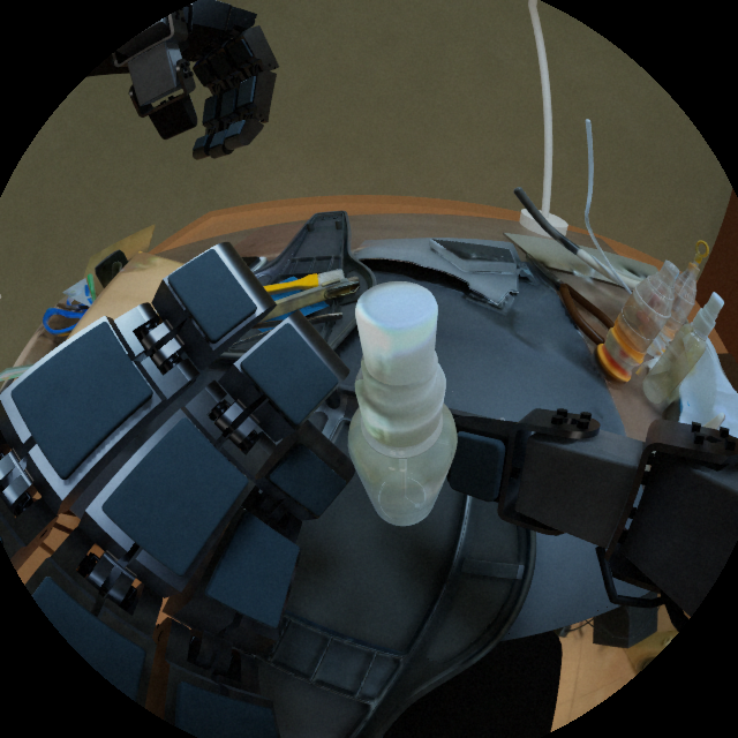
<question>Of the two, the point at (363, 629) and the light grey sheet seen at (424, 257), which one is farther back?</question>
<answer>the light grey sheet seen at (424, 257)</answer>
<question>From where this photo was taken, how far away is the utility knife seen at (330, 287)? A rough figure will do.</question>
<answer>roughly 0.27 metres</answer>
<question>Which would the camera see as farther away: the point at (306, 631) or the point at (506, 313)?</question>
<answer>the point at (506, 313)</answer>
